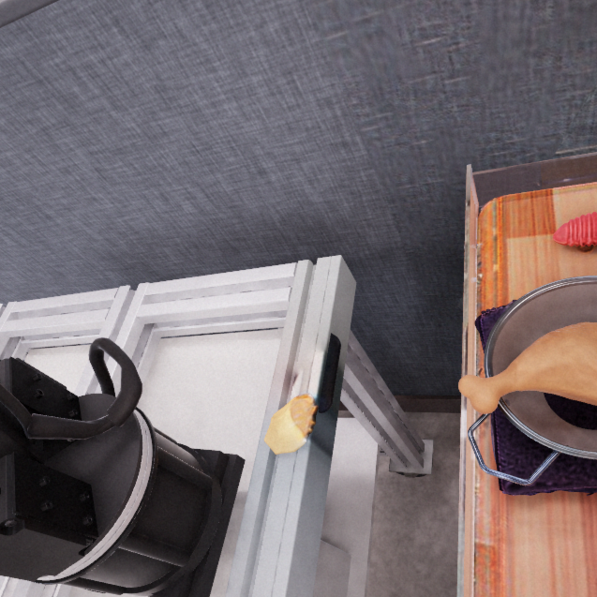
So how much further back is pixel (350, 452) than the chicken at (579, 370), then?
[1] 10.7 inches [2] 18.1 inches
2
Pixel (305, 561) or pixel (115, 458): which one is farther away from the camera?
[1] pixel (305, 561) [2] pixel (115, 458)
1
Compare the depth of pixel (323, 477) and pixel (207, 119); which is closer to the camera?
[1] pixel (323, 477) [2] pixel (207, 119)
1
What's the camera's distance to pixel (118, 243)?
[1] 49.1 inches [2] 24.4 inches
2
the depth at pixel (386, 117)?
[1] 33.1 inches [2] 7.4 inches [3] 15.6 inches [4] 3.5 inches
3
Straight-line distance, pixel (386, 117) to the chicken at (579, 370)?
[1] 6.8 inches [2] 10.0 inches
2
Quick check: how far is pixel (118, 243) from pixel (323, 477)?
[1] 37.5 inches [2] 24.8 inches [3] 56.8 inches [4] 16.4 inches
4
